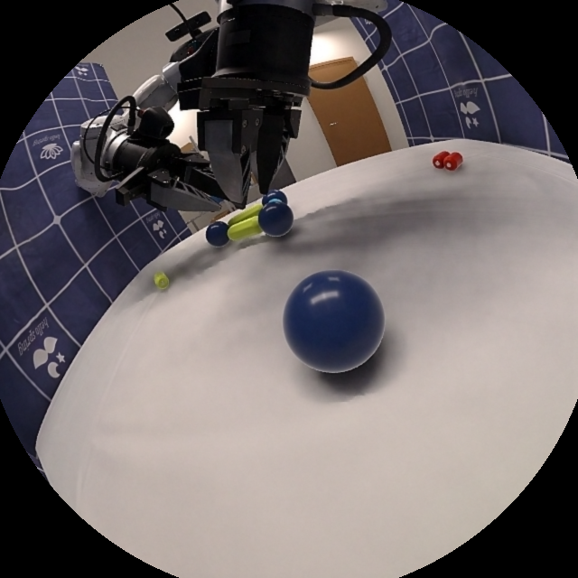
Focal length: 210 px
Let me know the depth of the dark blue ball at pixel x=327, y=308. The z-distance from the camera to the dark blue ball at pixel x=327, y=308 is 2.2 inches.
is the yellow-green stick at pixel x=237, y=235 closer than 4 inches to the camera no
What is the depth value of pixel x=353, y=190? The estimated depth of pixel x=353, y=190 from the camera is 9.3 inches.
